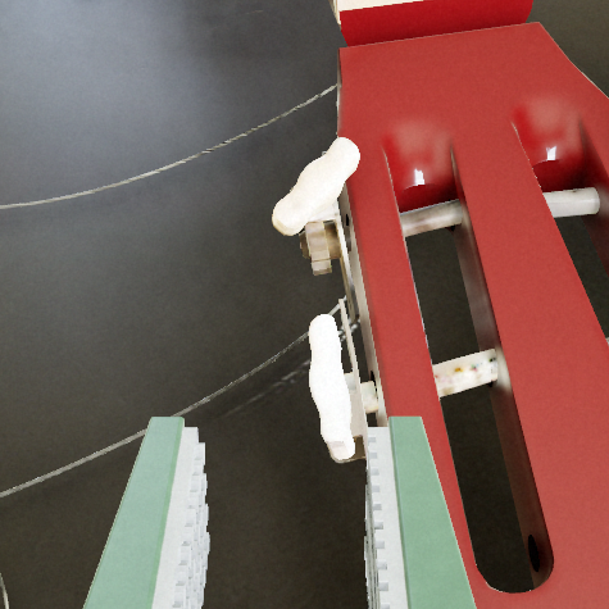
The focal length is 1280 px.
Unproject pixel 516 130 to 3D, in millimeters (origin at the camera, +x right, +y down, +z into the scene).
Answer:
(47, -38, 287)

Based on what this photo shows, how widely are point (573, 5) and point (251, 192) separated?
16.9 cm

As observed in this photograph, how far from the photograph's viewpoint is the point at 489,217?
0.271 meters

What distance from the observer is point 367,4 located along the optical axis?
1.003ft

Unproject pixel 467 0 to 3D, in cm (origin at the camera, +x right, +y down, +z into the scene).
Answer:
(3.8, -7.1, 30.9)

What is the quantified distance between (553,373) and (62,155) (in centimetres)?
24.3

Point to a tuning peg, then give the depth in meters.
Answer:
(344,427), 0.223 meters

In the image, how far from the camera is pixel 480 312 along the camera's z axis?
268 millimetres

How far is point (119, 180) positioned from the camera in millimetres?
427

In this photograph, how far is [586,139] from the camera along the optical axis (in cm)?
28.6

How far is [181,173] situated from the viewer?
428 millimetres

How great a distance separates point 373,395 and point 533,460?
1.45 inches

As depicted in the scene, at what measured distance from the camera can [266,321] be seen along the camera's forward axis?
0.363 meters

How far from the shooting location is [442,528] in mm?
157

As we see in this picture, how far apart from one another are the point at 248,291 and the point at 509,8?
0.368ft
